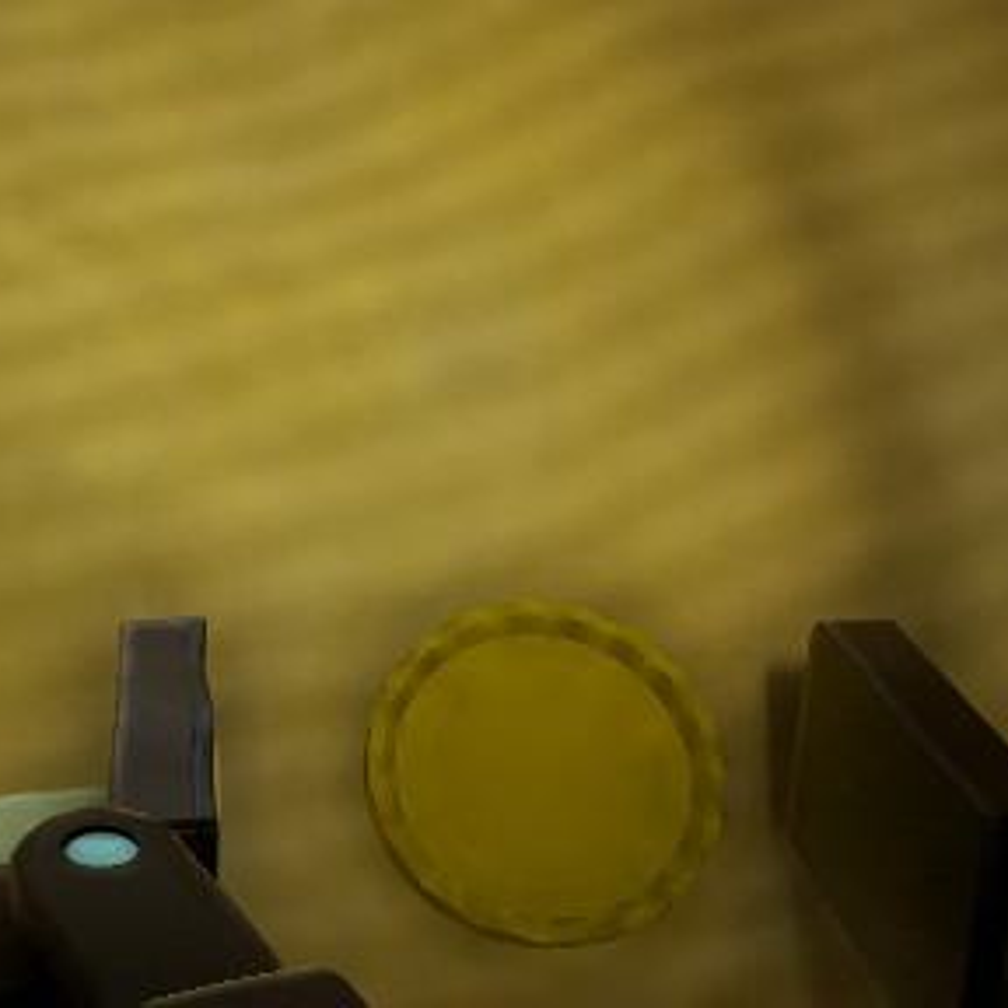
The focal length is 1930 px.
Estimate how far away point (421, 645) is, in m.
0.175
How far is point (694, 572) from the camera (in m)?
0.183
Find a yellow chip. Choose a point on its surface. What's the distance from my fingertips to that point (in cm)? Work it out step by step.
Where the fingertips would meet: at (494, 716), depth ~ 16.9 cm
Yellow chip: at (540, 827), depth ~ 17.0 cm
Forward = object depth - fingertip depth = 17.0 - 16.9 = 0.1 cm
Right of the fingertips ~ 0.4 cm
Down from the fingertips ~ 1.0 cm
Straight-line distance = sqrt(forward**2 + right**2 + down**2) = sqrt(0.1**2 + 0.4**2 + 1.0**2) = 1.1 cm
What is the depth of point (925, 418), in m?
0.186
